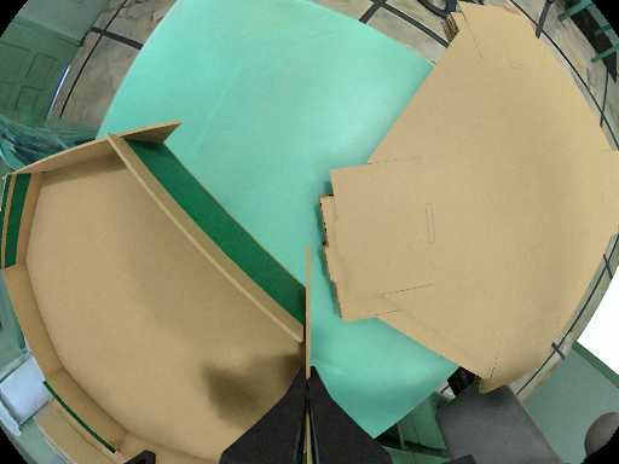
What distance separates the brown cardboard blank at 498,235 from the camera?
8.1 inches.
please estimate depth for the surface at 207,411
6.3 inches.
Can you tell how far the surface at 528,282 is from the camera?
8.4 inches.
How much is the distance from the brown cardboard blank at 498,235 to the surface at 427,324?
4.7 inches.
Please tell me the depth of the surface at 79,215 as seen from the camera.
5.1 inches.
